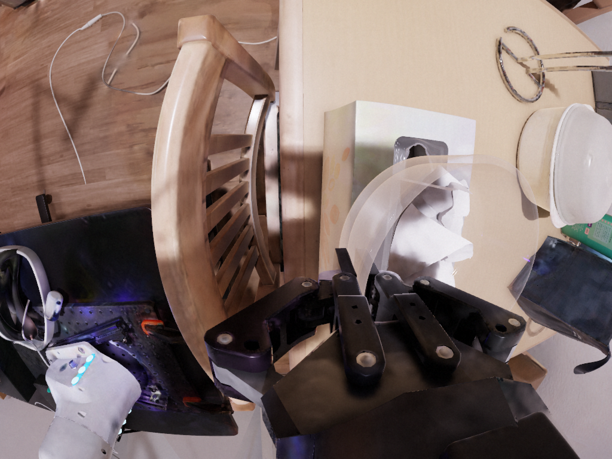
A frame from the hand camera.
As the crow flies, the wooden chair located at (206, 308) to the white domed lid located at (579, 171) is 0.516 meters.
Of the point at (371, 271) and the white domed lid located at (579, 171), the camera is farther from the white domed lid located at (579, 171).
Depth-wise, of the wooden chair located at (206, 308) and the point at (234, 395), the nearer is the point at (234, 395).
By my estimate, the point at (401, 104) is 0.304 meters from the camera.
Measured in 3D, the distance from the point at (401, 104) to the point at (371, 271) is 0.258 meters.
The camera depth at the point at (606, 239) is 0.300 meters.
The point at (234, 103) sits 0.958 meters from the camera.
The distance between the lens and the point at (511, 102) is 0.318 meters.
